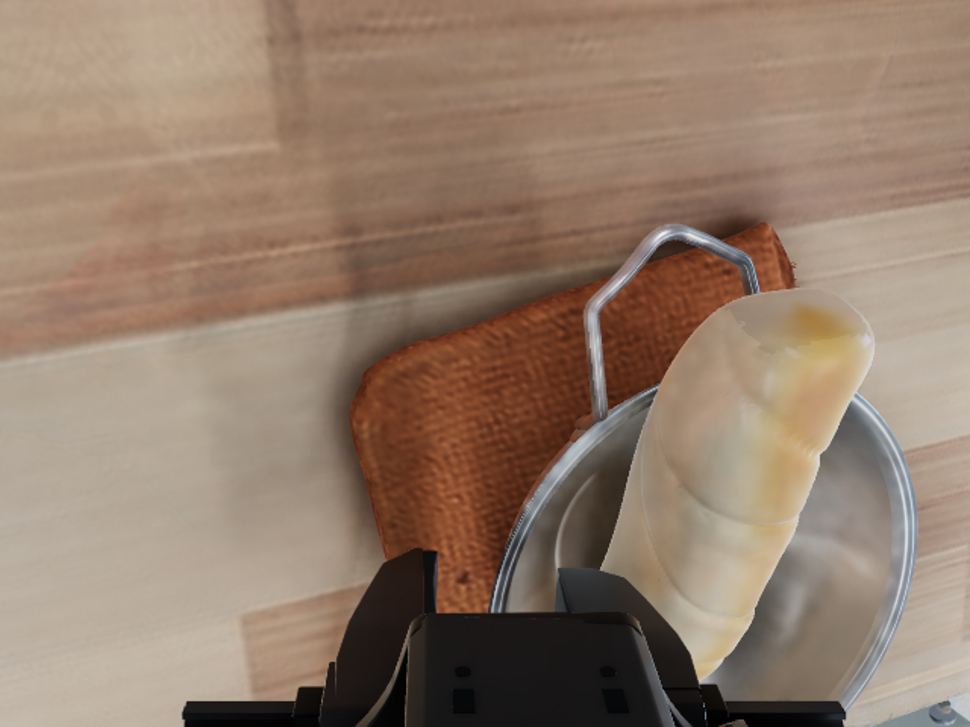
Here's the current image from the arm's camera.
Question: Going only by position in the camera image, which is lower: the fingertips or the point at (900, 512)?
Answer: The fingertips are lower in the camera image.

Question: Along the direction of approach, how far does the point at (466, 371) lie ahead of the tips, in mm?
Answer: Roughly 22 mm.

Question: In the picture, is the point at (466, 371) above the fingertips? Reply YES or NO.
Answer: YES.

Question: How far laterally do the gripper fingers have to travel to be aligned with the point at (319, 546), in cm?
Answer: It's 3.4 cm left.

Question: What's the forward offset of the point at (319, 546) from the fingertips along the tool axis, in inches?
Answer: The point at (319, 546) is 0.7 in ahead.

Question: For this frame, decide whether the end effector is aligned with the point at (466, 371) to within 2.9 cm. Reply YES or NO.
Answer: NO

